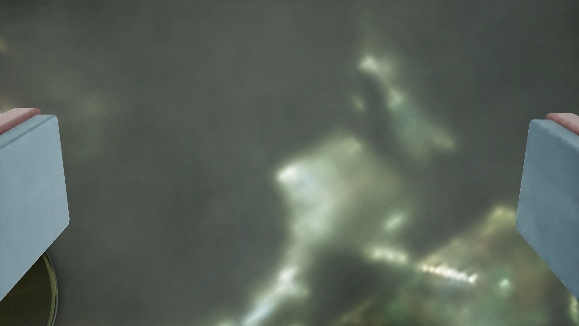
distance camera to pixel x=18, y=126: 8.8 cm
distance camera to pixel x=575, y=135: 8.5 cm
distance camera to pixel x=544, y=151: 8.9 cm
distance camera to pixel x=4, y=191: 7.8 cm
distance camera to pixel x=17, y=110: 9.4 cm
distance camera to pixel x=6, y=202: 7.9 cm
